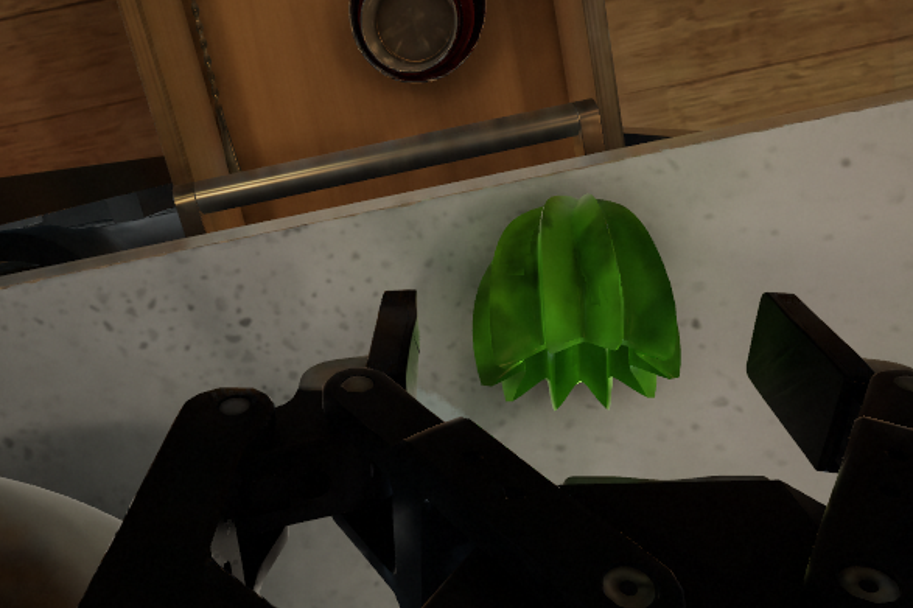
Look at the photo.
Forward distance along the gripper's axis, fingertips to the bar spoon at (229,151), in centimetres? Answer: 35.4 cm
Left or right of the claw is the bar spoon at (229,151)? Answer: left
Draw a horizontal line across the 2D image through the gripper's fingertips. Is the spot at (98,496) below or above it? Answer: below
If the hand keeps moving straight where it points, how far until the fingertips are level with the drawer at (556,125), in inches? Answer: 5.3 in
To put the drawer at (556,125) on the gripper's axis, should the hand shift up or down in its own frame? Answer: up
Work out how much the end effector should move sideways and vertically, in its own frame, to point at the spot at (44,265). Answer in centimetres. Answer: left: 26.1 cm / down: 8.2 cm
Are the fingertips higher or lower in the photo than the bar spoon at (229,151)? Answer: lower
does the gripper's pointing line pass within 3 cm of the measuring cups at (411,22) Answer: no
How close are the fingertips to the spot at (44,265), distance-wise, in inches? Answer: 14.4 in
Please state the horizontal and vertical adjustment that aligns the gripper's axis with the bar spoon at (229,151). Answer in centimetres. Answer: left: 18.0 cm / down: 4.4 cm
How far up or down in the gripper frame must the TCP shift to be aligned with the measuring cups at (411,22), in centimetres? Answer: up: 3.9 cm
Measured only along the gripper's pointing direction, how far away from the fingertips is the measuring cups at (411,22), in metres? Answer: 0.351 m
